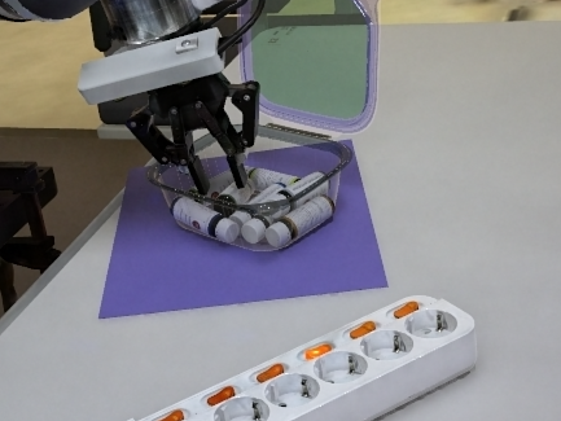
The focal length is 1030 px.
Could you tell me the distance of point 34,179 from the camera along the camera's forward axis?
1094mm

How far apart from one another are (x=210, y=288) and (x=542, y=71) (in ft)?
1.994

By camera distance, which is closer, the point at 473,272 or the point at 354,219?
the point at 473,272

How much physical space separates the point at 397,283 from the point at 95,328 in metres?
0.270

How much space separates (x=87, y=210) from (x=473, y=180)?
185.4cm

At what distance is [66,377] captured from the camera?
0.836m

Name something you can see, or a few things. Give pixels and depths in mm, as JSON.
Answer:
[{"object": "purple sheet", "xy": [178, 277], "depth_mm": 959}]

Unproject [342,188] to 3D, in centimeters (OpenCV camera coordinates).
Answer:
(6.5, -2.3, 108.9)

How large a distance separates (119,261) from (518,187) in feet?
1.337

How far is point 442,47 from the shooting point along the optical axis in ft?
4.768

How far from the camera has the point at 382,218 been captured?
102.3 cm

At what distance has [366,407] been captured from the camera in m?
0.733

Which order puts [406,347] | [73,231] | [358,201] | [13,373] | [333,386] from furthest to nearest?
[73,231] → [358,201] → [13,373] → [406,347] → [333,386]

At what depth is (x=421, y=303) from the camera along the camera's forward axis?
81.5 cm

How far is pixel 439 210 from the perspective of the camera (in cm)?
102.4

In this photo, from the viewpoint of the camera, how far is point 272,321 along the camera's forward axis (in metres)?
0.878

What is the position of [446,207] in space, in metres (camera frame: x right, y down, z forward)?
(0.164, -0.002, 1.028)

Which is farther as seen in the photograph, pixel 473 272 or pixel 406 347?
pixel 473 272
